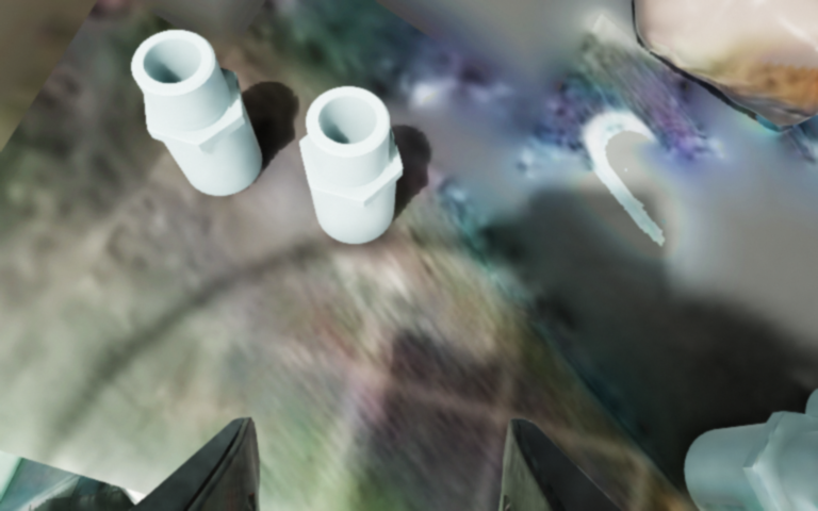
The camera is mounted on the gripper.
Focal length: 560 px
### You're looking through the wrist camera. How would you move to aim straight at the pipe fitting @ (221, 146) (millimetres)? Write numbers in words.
Left by fifty-six millimetres and up by twenty-one millimetres.

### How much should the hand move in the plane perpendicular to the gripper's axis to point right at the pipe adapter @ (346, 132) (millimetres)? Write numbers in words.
Left by twelve millimetres and up by twenty-six millimetres.

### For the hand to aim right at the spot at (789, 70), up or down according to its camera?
Up.

